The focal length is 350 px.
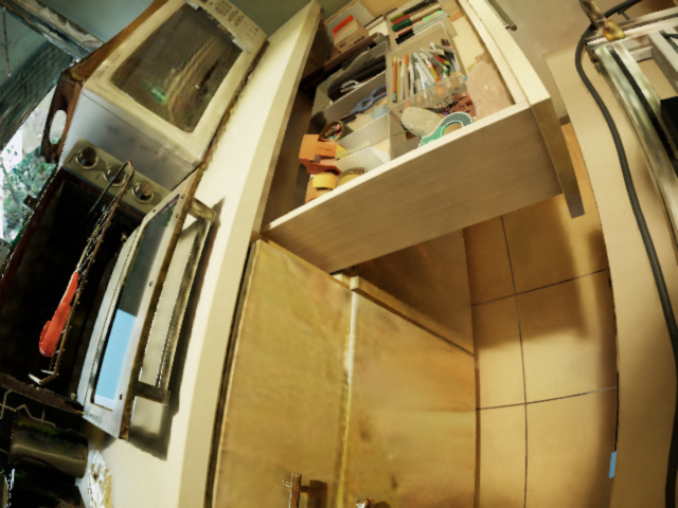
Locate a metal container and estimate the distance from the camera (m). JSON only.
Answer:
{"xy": [39, 441], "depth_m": 0.460}

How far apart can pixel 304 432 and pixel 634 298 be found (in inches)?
16.02

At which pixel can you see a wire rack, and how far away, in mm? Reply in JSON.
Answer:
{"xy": [95, 251], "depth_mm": 333}

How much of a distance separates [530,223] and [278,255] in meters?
0.99

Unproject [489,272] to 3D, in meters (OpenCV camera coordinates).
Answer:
(0.529, 0.065, 1.147)

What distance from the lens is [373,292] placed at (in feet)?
2.06

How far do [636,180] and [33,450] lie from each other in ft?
3.45

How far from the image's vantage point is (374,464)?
0.50 meters

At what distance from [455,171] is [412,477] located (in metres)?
0.55

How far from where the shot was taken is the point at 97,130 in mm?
551

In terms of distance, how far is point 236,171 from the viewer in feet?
1.67

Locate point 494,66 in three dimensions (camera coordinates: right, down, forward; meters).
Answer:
(0.275, -0.334, 0.517)

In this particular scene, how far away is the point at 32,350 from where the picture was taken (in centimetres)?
50.9

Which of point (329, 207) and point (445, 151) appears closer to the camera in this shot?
point (445, 151)

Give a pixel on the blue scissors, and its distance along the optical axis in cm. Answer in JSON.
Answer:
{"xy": [357, 110], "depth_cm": 71.4}

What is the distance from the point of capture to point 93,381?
1.247 ft

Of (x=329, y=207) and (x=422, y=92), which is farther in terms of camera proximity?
(x=422, y=92)

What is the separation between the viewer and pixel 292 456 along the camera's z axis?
0.39 metres

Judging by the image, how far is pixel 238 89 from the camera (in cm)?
74.7

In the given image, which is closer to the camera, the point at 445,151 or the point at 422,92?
the point at 445,151
